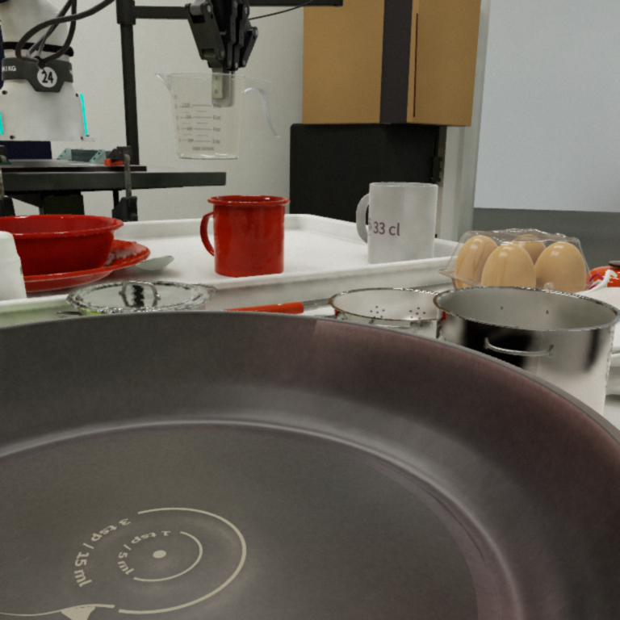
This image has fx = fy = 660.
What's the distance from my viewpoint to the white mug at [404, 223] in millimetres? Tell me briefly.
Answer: 762 millimetres from the camera.
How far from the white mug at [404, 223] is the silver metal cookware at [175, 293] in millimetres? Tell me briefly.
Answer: Looks like 357 millimetres.
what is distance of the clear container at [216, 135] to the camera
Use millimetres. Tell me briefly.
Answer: Roughly 679 millimetres from the viewpoint.
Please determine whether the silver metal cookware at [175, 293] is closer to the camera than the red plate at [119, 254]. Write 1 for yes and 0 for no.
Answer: 1
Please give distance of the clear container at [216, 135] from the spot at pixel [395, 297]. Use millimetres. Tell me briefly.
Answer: Somewhere around 285 millimetres.
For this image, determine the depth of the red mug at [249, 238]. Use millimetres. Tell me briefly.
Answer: Somewhere near 699 millimetres.
